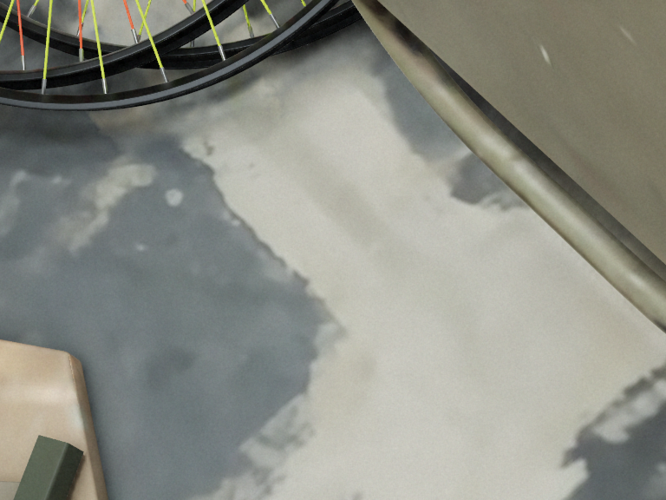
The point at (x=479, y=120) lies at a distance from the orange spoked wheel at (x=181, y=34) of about 10 in.
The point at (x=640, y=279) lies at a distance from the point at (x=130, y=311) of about 15 in.
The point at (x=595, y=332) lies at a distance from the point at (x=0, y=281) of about 18 in.
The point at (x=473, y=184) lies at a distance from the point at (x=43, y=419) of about 14 in.
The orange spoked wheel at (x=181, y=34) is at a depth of 37 in.
